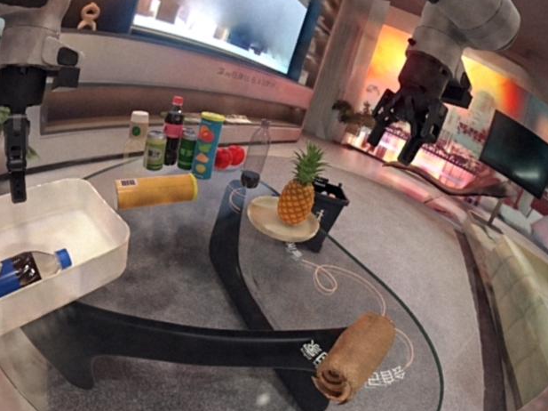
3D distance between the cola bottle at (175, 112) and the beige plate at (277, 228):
18.2 inches
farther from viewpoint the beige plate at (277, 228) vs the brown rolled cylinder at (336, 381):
The beige plate
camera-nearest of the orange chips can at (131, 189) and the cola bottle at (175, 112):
The orange chips can
